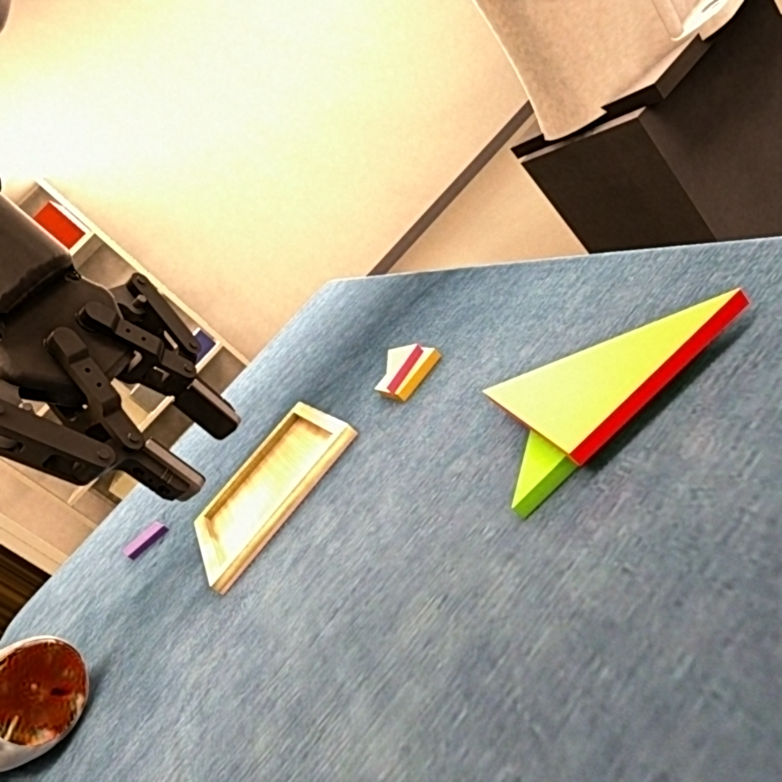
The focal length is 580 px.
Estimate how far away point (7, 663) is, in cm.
32.2
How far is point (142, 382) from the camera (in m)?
0.339
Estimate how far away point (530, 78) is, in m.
0.435
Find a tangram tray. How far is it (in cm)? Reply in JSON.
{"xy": [236, 509], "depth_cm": 39.4}
